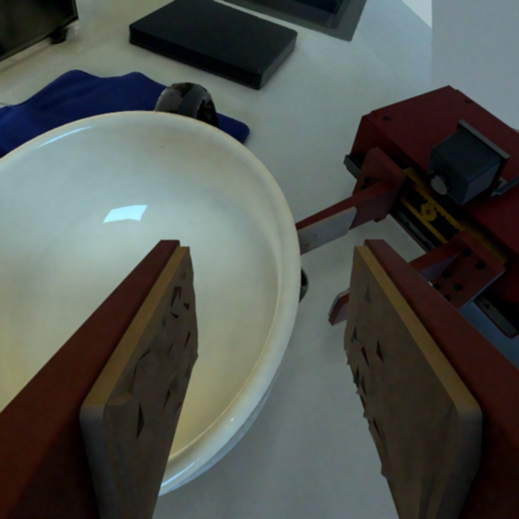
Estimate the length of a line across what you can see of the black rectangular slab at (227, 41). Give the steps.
Physical size ≈ 14.2 cm
Opposite edges: (150, 13), (281, 62)
Size in the image = √((281 - 150)² + (62 - 13)²) = 140 px
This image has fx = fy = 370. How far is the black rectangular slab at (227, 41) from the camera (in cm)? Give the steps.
Distance = focal length × physical size / size in the image = 370 × 14.2 / 140 = 37.5 cm
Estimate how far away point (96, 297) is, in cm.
14.1
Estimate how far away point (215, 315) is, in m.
0.14
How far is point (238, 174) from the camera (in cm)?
10.7
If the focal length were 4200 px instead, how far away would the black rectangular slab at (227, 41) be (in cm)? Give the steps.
Distance = focal length × physical size / size in the image = 4200 × 14.2 / 140 = 426.0 cm
